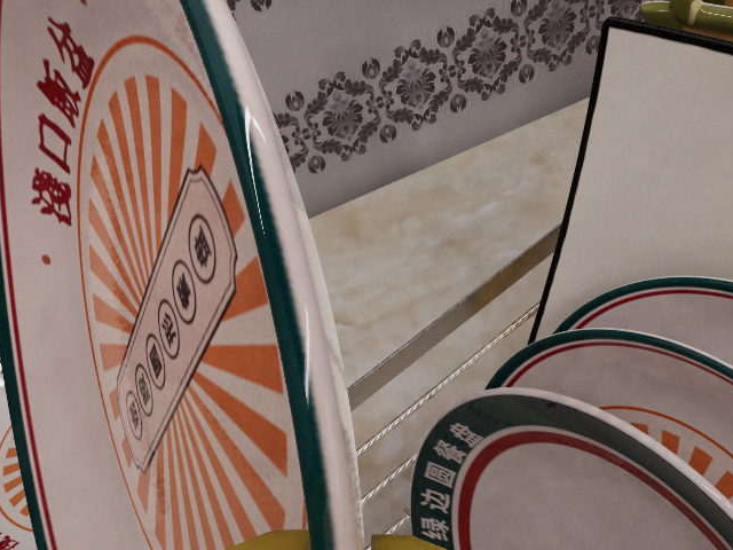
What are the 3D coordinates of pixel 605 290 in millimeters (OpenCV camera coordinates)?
(103, 7, 338)

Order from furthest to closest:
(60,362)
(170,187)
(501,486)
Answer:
(501,486)
(60,362)
(170,187)

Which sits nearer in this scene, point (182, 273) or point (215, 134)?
point (215, 134)

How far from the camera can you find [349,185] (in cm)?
60.9

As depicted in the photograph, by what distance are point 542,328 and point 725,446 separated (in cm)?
11.9

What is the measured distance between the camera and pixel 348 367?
49.7 cm

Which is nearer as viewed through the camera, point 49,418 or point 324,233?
point 49,418

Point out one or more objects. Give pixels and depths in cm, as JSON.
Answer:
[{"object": "silver wire dish rack", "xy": [489, 288], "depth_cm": 36.8}]

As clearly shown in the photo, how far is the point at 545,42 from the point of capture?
59.8 cm

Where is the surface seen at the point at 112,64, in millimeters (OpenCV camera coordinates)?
(-53, -44, 161)

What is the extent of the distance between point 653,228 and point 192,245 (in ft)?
0.745

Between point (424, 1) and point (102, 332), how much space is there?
40.8cm

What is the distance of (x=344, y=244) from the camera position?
579 millimetres

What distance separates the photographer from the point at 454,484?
313 mm

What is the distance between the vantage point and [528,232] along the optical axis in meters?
0.546

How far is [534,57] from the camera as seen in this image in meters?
0.602

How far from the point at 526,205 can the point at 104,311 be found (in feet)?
1.356

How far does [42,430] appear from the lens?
0.750 ft
